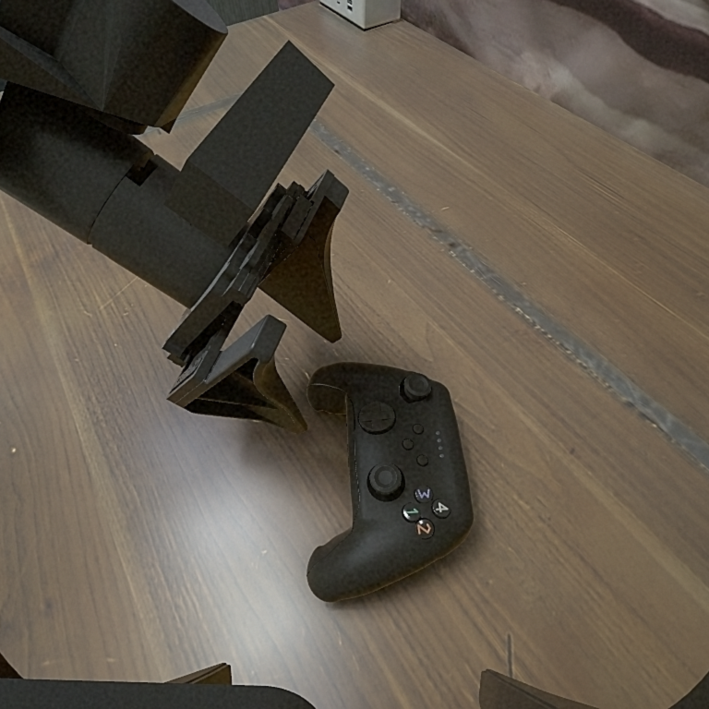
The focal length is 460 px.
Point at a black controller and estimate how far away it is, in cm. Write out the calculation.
Pixel: (414, 422)
Edges: (390, 366), (390, 584)
Size in the image = 584 − 366 = 218 px
Actual size ≈ 13.4 cm
Depth = focal length × actual size ÷ size in the image = 460 × 13.4 ÷ 218 = 28.3 cm
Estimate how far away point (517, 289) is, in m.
0.410
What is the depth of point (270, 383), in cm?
23.7
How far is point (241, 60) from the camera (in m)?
0.673
